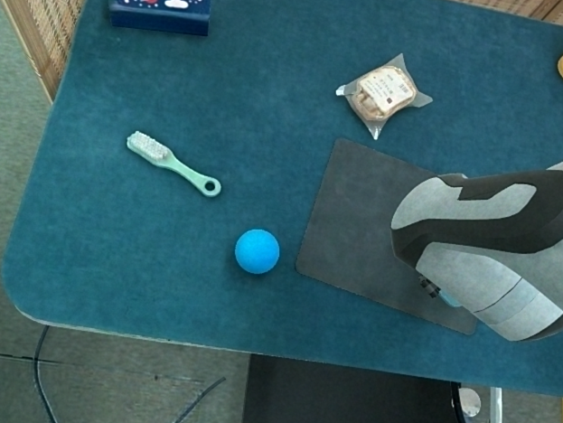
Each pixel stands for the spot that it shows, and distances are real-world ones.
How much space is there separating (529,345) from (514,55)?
54.3 centimetres

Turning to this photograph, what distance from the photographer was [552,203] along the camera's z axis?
296 millimetres

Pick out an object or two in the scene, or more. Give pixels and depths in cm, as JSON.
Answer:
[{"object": "light green brush", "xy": [150, 149], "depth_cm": 77.4}, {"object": "dark blue box", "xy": [133, 1], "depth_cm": 82.4}, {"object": "blue ball", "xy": [254, 243], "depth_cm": 71.1}]

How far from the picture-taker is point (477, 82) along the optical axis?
0.951m

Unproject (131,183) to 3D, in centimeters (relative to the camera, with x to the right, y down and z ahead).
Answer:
(-22.9, -4.3, 77.4)

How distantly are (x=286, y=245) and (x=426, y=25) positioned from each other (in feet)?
1.697

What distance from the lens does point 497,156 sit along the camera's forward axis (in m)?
0.905

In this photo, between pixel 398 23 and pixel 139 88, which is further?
pixel 398 23

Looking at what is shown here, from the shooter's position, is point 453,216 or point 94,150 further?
point 94,150

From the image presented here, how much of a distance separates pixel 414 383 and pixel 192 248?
830 mm

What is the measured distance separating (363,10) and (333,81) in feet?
0.561

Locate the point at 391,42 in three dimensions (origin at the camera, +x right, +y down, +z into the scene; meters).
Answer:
(0.202, -0.310, 0.947)

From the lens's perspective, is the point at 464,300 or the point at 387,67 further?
the point at 387,67

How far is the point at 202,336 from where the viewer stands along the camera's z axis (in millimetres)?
719

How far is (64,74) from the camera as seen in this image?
81.3 cm

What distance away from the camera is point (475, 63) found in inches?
37.98

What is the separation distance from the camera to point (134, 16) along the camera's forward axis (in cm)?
83.2

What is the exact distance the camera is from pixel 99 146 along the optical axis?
784 mm
